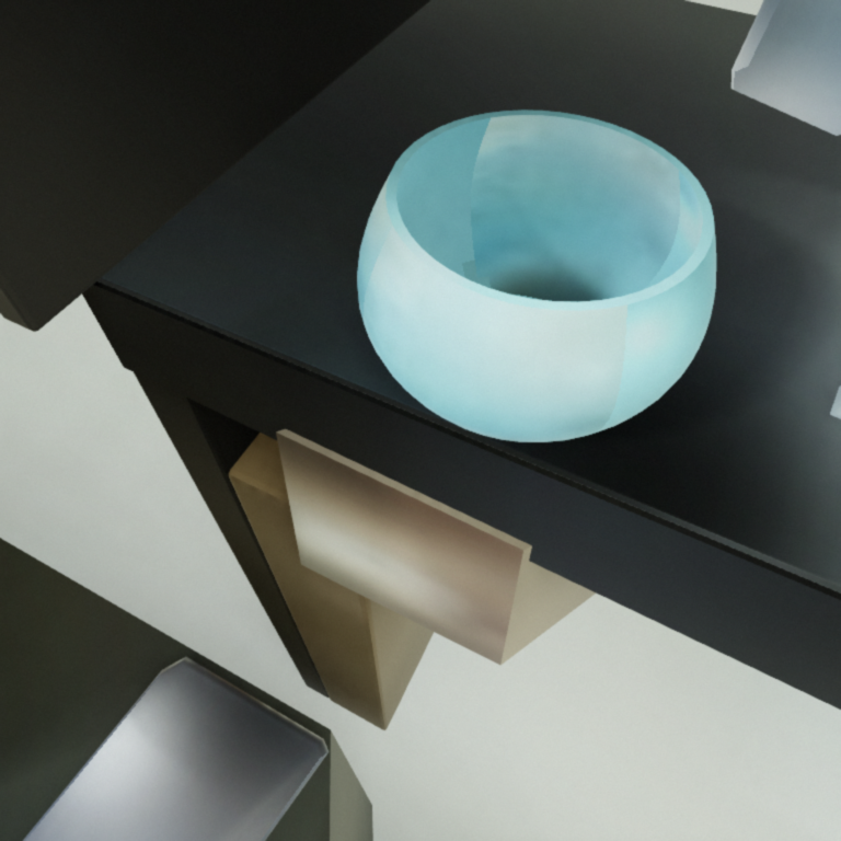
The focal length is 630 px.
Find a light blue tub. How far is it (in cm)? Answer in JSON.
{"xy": [467, 234], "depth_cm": 24.1}
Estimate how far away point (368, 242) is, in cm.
18.2
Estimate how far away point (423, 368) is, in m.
0.172
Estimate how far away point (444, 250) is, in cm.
24.0
